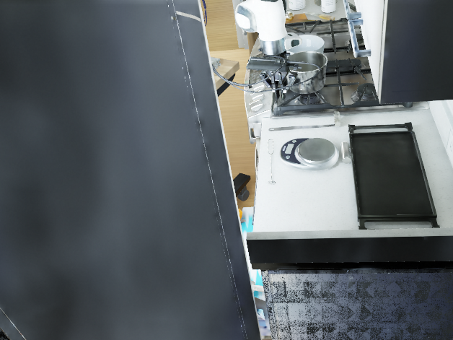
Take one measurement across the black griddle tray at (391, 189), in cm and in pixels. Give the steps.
True size ≈ 22.1 cm
Edges: (353, 180), (425, 172)
Size in pixels = √((425 - 353)² + (180 - 172)²) = 72 px
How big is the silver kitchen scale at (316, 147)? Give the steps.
True size ≈ 20.2 cm
Edges: (279, 154), (338, 154)
Size in pixels = 338 - 279 = 59 px
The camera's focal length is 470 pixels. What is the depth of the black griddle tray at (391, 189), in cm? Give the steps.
Depth = focal length · true size / size in pixels = 470 · 22.1 / 72 = 144.3 cm
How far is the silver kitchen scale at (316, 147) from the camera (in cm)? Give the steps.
Depth = focal length · true size / size in pixels = 470 · 20.2 / 59 = 160.9 cm
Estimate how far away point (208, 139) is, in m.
1.054
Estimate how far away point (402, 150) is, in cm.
156.3
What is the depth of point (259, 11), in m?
1.415
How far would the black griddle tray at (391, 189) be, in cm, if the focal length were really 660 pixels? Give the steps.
Depth = focal length · true size / size in pixels = 660 · 22.1 / 72 = 202.6 cm
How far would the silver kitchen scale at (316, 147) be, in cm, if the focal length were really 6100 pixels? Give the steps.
Depth = focal length · true size / size in pixels = 6100 · 20.2 / 59 = 2088.5 cm
